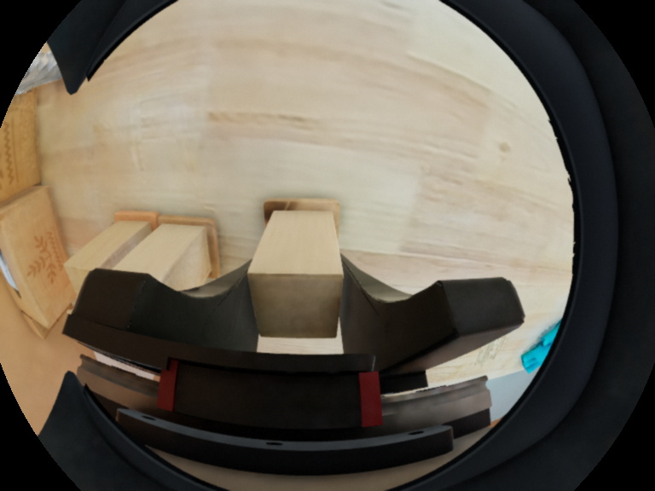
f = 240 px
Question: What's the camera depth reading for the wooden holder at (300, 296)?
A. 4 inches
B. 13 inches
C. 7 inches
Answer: A

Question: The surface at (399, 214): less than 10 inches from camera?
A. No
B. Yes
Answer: B

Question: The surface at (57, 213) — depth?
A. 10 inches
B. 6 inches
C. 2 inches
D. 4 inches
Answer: B

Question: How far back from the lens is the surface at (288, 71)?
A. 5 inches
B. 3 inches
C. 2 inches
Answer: A

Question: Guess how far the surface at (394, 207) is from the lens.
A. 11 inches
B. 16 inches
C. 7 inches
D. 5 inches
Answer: C

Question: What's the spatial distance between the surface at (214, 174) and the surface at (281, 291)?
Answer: 4 inches

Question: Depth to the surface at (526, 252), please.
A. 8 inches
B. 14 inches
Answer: A

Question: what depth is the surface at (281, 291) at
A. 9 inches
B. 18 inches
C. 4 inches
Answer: C

